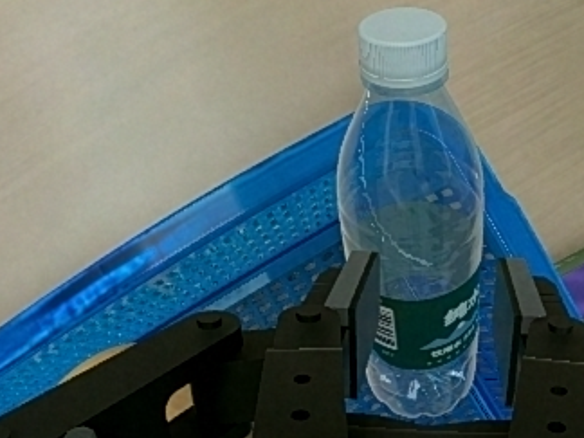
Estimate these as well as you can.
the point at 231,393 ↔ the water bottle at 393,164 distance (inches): 4.9
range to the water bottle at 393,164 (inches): 8.5
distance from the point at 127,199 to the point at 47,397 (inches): 11.5
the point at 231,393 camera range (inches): 4.5
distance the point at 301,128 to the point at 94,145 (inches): 5.2
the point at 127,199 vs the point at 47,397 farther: point at 127,199
